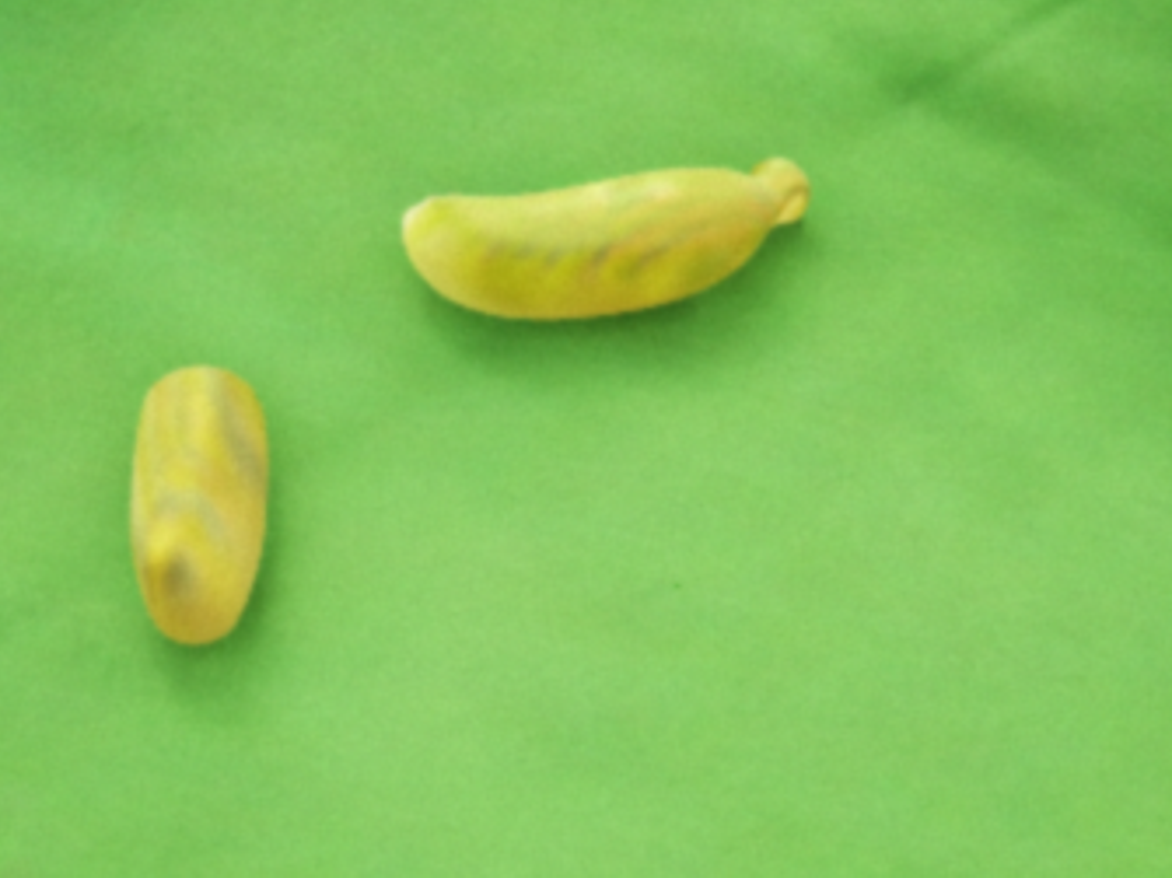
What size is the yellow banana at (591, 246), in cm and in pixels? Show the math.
Real size ≈ 5.6 cm
Edges: (417, 267), (772, 226)
Size in the image = √((772 − 417)² + (267 − 226)²) = 357 px
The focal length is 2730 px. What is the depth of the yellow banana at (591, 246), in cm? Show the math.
Depth = focal length × real size / size in the image = 2730 × 5.6 / 357 = 42.8 cm
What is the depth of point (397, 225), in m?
0.443
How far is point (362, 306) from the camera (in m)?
0.430
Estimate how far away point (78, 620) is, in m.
0.389
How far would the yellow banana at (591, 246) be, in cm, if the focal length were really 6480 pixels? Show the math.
Depth = focal length × real size / size in the image = 6480 × 5.6 / 357 = 101.6 cm
